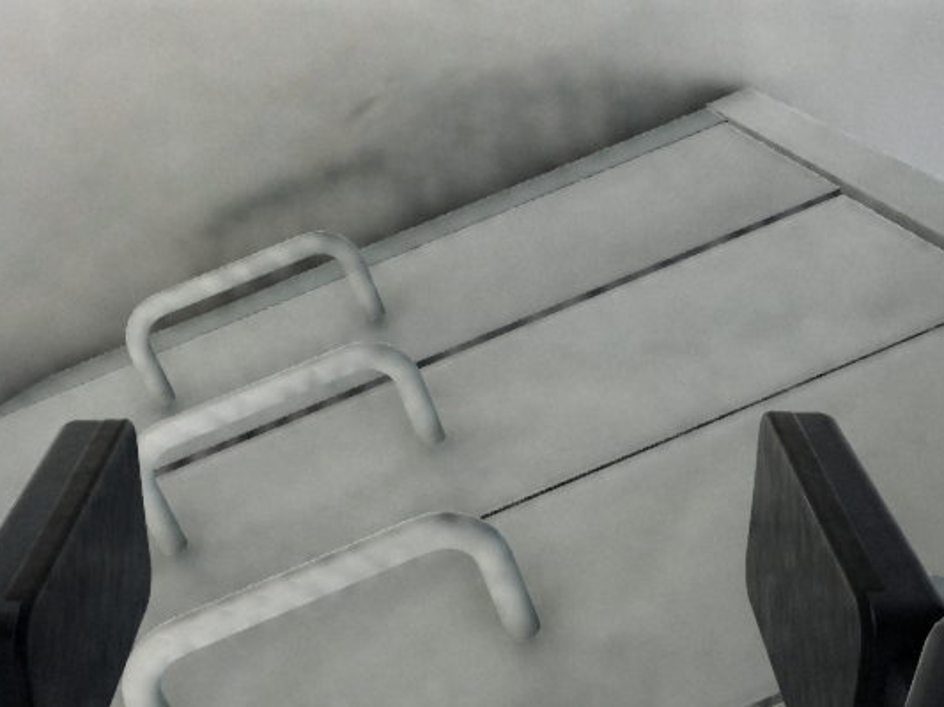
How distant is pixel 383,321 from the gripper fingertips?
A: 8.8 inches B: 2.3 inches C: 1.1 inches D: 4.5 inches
A
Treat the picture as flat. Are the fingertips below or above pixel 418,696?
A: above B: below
A
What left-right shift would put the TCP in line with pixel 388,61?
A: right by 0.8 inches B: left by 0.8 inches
B
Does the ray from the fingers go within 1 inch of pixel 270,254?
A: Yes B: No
B
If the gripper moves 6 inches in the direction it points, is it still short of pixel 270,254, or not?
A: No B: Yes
B
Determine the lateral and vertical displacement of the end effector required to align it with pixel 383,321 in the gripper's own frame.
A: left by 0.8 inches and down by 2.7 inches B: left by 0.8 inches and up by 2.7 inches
A
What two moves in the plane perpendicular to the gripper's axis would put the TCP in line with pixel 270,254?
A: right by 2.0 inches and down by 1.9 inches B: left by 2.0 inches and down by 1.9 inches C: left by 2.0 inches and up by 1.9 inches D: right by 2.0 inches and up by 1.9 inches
B
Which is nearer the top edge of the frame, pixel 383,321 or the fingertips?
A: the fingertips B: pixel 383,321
B
